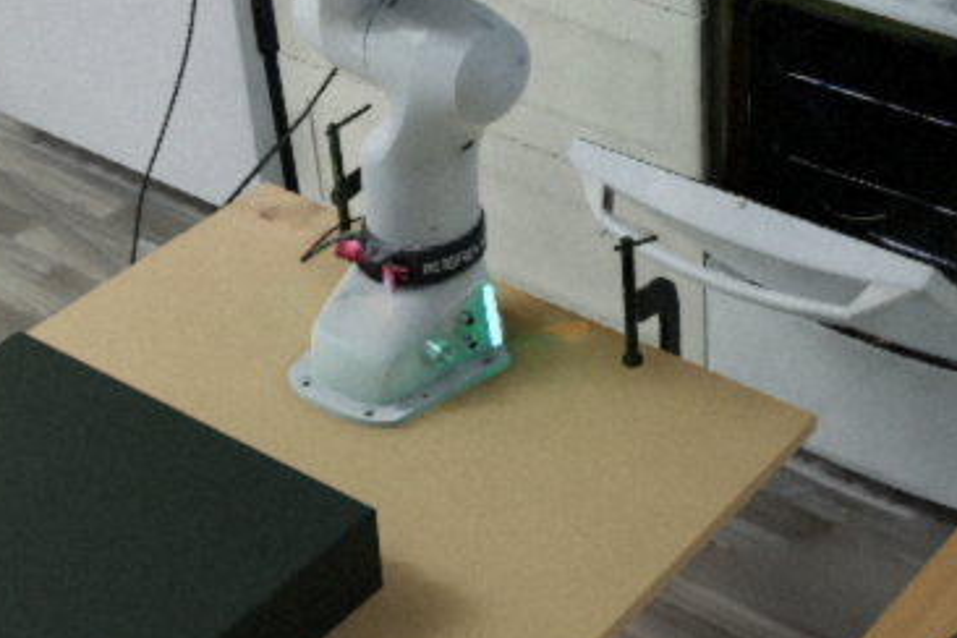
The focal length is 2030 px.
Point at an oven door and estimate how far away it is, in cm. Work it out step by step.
Pixel: (746, 239)
Edge pixels: (782, 313), (814, 222)
Apparent span = √((814 - 782)² + (313 - 222)²) = 96 px
True span ≈ 11.0 cm
Depth = focal length · true span / apparent span = 2030 · 11.0 / 96 = 232.6 cm
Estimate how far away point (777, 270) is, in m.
2.44
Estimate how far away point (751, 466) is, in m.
1.85
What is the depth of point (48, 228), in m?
3.56
